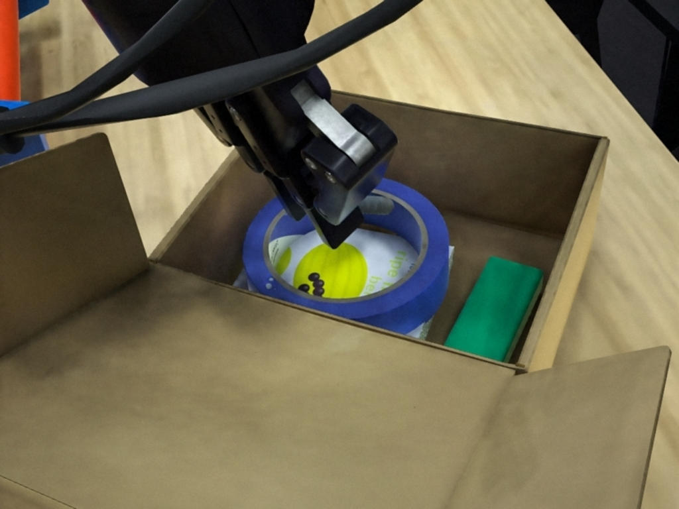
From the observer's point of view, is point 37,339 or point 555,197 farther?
point 555,197

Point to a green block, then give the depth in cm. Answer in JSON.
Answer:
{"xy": [510, 291], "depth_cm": 43.2}

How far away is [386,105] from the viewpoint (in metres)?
0.465

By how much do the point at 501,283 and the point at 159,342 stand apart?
182 millimetres

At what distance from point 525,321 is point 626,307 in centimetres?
5.6

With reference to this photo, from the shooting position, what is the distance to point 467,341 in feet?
1.353

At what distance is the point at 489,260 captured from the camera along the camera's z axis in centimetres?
44.9

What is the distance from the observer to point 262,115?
32.1cm

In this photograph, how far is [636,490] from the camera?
0.727 ft

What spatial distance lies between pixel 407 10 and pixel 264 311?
0.190 metres

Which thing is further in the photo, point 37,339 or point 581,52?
point 581,52

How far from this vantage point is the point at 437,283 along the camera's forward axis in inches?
16.53

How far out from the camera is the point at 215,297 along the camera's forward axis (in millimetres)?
370

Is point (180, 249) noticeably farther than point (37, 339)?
Yes

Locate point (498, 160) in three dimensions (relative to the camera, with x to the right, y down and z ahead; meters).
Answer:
(0.083, -0.049, 0.459)

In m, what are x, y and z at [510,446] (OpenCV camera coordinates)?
(0.054, 0.061, 0.279)

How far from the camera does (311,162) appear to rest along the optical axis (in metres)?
0.312

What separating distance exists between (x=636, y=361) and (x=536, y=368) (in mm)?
75
